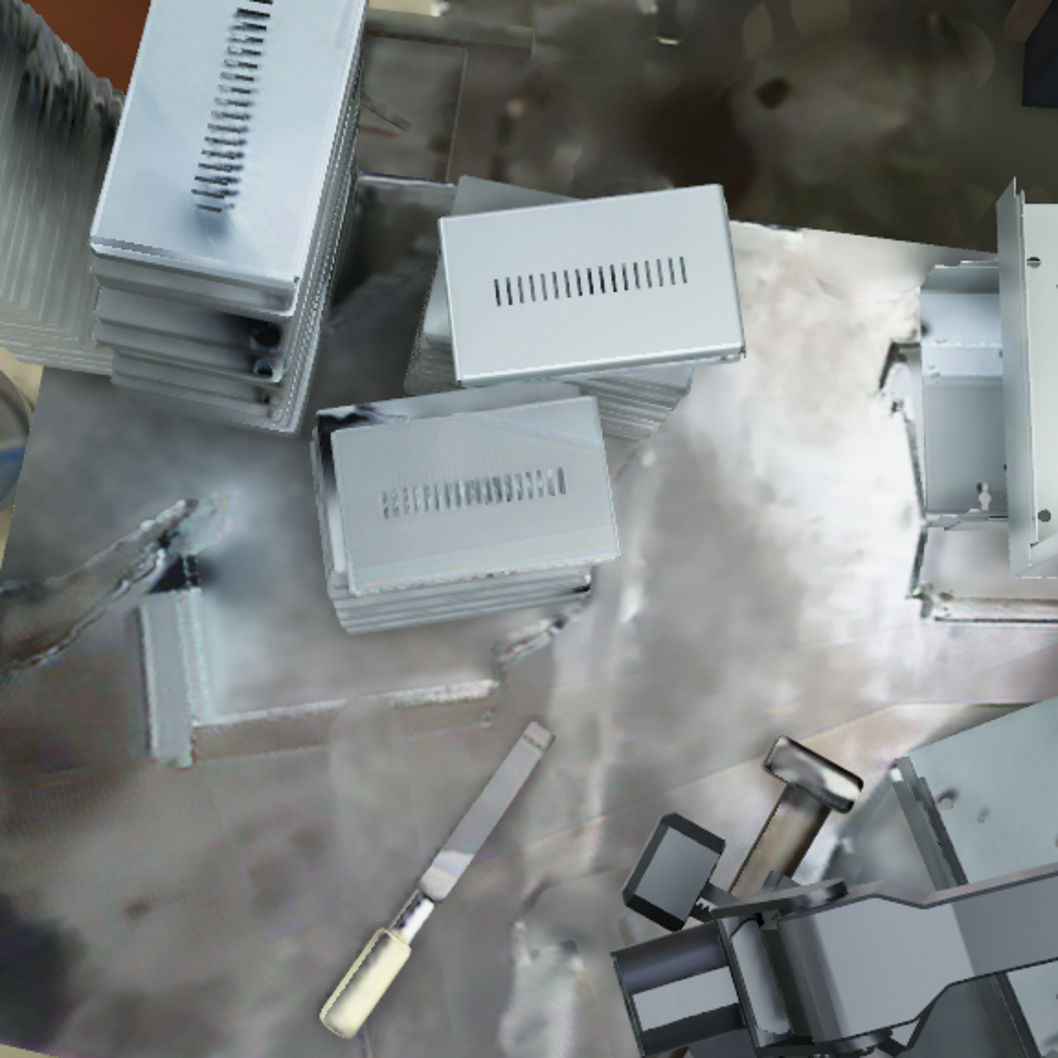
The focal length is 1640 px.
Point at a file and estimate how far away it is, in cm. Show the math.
Pixel: (526, 754)
Opposite edges: (332, 1030), (543, 729)
Span in pixels = √((543 − 332)² + (1030 − 729)²) = 368 px
Physical span ≈ 23.8 cm
Distance = focal length × physical span / span in pixels = 1640 × 23.8 / 368 = 106.1 cm
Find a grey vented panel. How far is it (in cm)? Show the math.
Pixel: (662, 331)
Opposite edges: (446, 302), (734, 268)
Span in pixels = √((734 − 446)² + (302 − 268)²) = 290 px
Physical span ≈ 17.4 cm
Distance = focal length × physical span / span in pixels = 1640 × 17.4 / 290 = 98.4 cm
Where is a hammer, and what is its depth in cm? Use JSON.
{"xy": [788, 818], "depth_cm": 107.0}
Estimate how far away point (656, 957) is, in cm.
84.7
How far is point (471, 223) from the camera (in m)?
0.994
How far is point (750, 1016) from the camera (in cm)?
82.4
